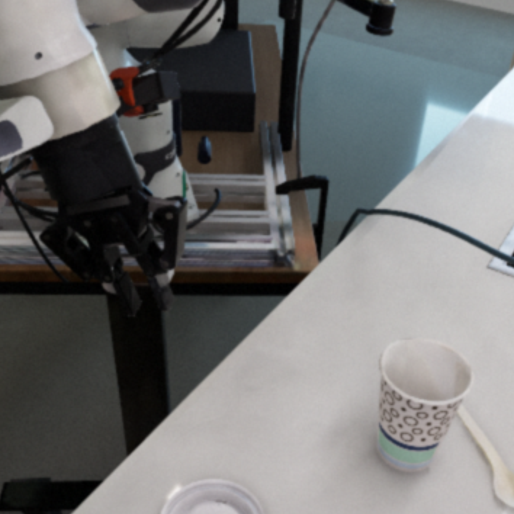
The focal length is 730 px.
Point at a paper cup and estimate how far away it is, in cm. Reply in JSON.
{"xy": [404, 431], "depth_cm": 68.6}
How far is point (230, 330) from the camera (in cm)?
219.8
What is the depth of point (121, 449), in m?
1.810
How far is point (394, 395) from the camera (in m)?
0.666
